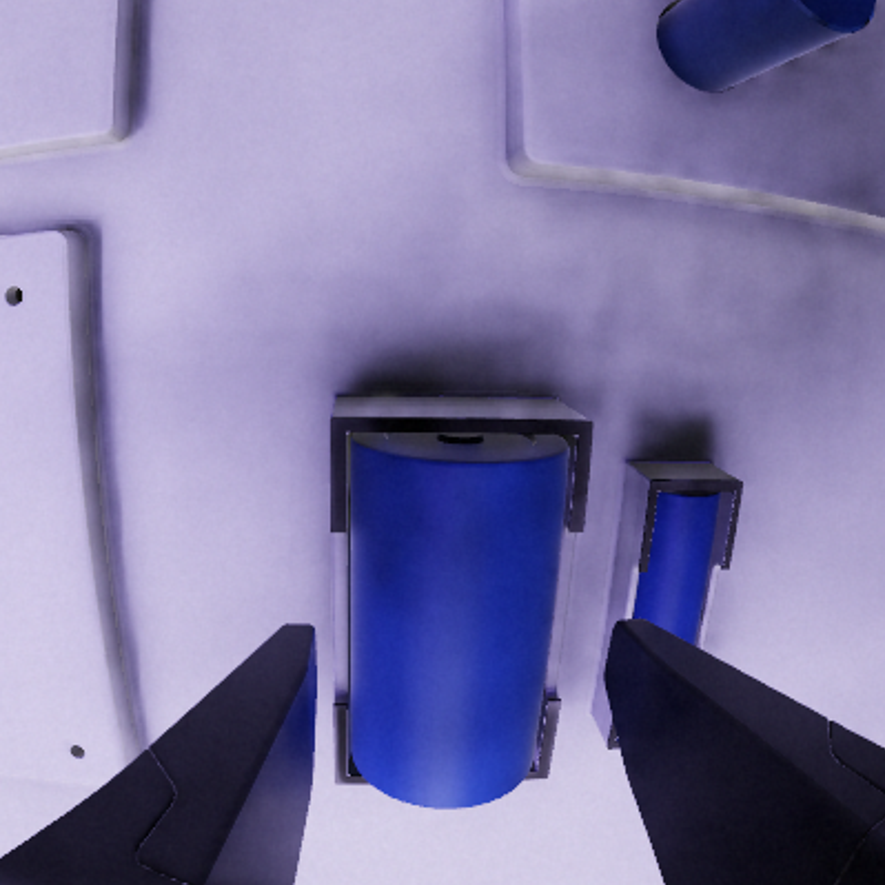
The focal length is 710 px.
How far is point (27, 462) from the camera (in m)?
0.115
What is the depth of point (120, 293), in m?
0.116
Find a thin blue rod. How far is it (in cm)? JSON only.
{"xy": [677, 540], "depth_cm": 11.4}
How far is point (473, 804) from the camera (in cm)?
10.7
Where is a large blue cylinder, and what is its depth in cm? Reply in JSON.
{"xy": [413, 544], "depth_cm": 9.6}
